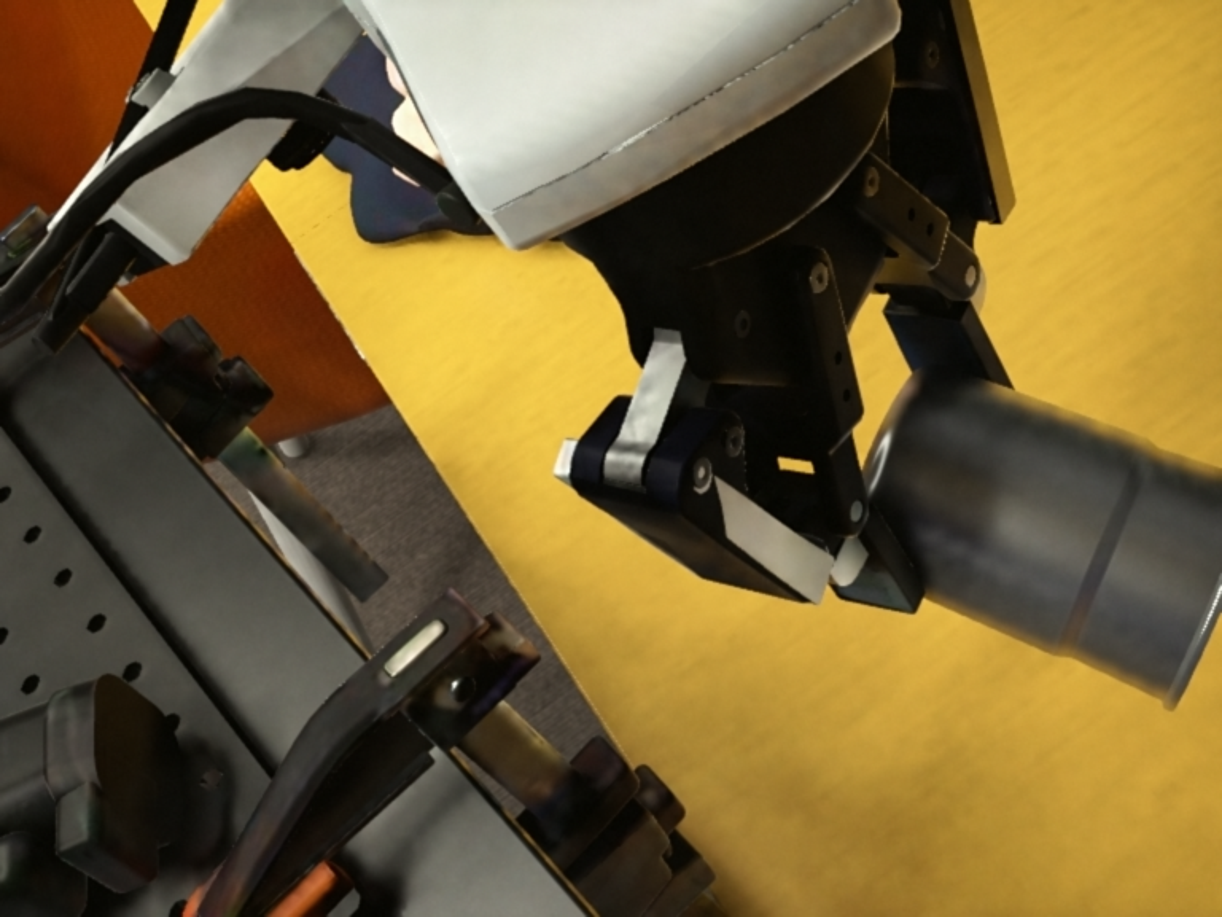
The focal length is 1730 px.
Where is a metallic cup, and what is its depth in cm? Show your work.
Location: (1082, 526)
Endpoints: (999, 631), (1096, 420)
Size in pixels = sqrt((1096 - 999)**2 + (631 - 420)**2) = 232 px
Physical size ~ 5.3 cm
Depth = focal length * physical size / size in pixels = 1730 * 5.3 / 232 = 39.5 cm
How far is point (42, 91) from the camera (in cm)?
150.3
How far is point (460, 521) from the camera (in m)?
1.729
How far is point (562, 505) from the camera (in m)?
0.705
